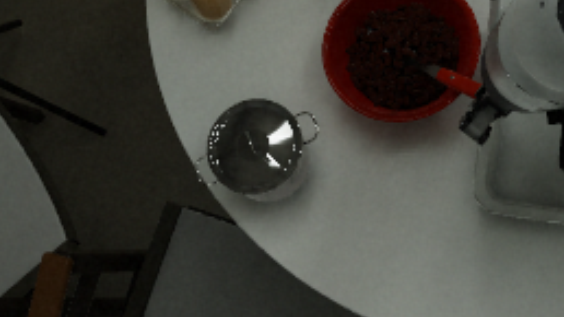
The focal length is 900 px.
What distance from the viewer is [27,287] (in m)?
1.33

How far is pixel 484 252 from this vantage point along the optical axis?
35.63 inches

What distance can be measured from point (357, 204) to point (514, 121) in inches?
7.31

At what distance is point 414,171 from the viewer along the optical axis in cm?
94.4

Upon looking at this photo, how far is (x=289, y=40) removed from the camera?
1.02m

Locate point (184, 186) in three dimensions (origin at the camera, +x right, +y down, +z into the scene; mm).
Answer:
(-188, 56, 1777)

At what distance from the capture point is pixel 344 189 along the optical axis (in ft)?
3.14

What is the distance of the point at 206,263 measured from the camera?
51.06 inches

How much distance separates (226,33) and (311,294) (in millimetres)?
420

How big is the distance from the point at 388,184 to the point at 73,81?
110.7 centimetres

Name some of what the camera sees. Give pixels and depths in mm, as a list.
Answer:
- steel cooking pot (283, 186): 929 mm
- round lid (239, 143): 922 mm

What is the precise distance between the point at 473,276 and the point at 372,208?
126 mm

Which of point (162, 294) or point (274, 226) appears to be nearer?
point (274, 226)

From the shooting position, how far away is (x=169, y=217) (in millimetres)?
1292

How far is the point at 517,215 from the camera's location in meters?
0.88

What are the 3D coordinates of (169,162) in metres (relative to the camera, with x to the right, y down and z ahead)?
(-0.220, 0.009, 1.798)
